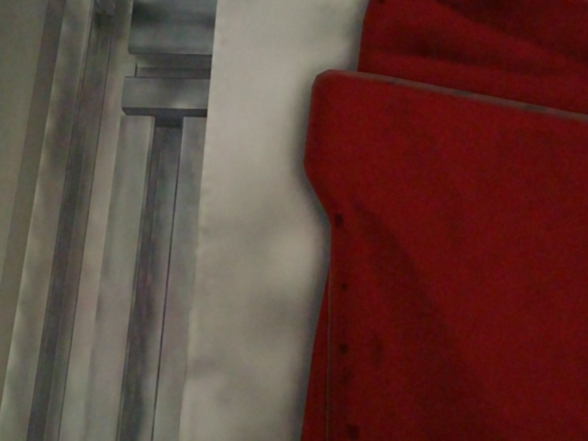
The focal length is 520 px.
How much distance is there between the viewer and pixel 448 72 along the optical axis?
135 mm

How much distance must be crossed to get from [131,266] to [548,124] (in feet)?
0.39

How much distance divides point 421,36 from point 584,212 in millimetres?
62

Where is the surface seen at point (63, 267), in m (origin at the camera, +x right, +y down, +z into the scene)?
(-0.079, 0.016, 0.184)

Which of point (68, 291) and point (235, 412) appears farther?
point (68, 291)

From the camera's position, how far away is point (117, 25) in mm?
199

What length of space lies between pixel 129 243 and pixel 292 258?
0.170 ft

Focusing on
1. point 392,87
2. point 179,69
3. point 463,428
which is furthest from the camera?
point 179,69

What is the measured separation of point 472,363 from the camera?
0.11 metres

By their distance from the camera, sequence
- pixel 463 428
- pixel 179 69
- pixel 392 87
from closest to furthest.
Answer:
pixel 463 428
pixel 392 87
pixel 179 69

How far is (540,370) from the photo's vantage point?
4.42 inches

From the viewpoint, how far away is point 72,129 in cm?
18.9

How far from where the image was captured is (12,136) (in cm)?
17.8

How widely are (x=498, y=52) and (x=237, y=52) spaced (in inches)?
2.76

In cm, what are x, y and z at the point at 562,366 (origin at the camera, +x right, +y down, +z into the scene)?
(6.0, 3.3, 11.2)

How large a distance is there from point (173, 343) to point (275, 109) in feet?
0.23

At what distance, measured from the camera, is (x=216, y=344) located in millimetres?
124

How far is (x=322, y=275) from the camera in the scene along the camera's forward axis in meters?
0.13

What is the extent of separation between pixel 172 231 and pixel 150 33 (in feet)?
0.21

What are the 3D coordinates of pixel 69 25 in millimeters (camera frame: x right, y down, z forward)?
(-83, -72, 200)

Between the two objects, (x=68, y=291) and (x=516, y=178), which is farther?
(x=68, y=291)

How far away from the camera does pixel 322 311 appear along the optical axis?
0.397 ft

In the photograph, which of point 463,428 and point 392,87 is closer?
point 463,428
